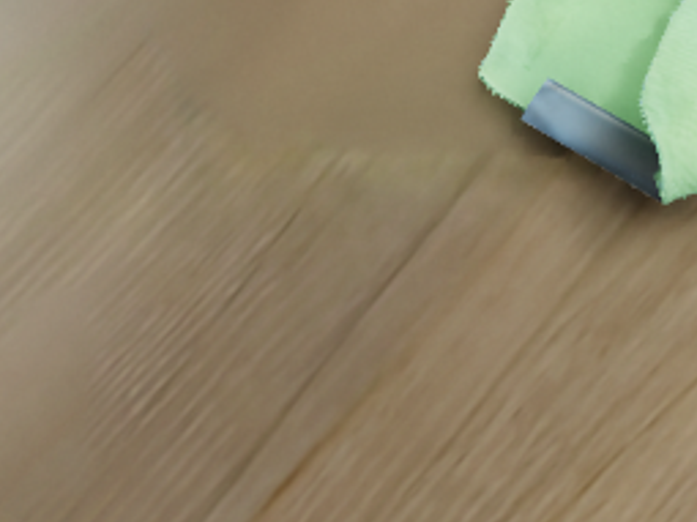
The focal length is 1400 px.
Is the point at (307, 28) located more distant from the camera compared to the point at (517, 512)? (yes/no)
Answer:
Yes
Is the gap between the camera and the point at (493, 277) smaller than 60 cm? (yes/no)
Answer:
Yes
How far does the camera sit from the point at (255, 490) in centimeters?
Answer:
33 cm
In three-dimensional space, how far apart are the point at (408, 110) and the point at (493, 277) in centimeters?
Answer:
5 cm
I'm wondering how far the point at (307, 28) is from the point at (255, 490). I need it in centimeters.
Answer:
13 cm
